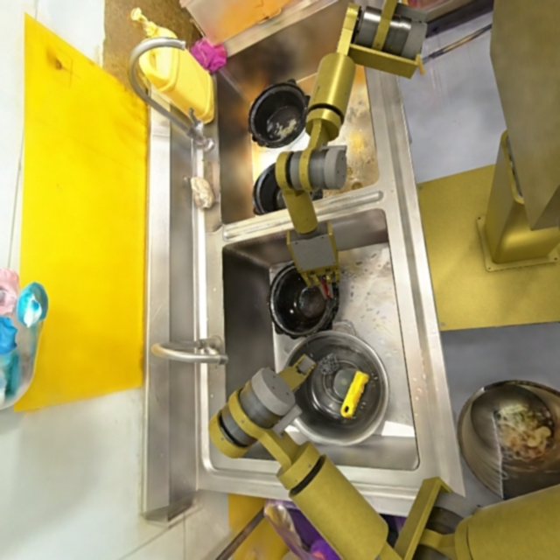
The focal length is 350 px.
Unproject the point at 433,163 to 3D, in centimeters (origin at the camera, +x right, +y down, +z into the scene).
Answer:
(63.9, -48.6, 144.4)

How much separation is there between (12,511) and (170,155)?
2.549 feet

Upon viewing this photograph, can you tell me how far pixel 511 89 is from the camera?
452 mm

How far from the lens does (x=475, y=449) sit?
1065 mm

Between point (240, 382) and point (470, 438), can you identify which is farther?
point (470, 438)

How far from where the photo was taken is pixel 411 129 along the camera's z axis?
151.0 centimetres

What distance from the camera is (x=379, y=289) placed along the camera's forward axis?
94.1 cm

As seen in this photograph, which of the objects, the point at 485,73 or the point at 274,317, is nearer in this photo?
the point at 274,317

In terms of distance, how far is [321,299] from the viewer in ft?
3.10

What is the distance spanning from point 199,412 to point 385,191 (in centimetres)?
65.5

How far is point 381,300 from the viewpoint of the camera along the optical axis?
93.3 centimetres

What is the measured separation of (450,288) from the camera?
1.09 m

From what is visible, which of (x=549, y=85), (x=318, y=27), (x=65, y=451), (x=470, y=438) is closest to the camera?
(x=549, y=85)

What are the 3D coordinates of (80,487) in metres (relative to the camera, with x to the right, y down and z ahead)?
(-0.349, 0.364, 0.609)

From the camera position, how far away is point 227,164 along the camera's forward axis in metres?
0.98

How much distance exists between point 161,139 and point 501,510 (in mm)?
962

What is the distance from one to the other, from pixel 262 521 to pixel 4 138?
1.18m
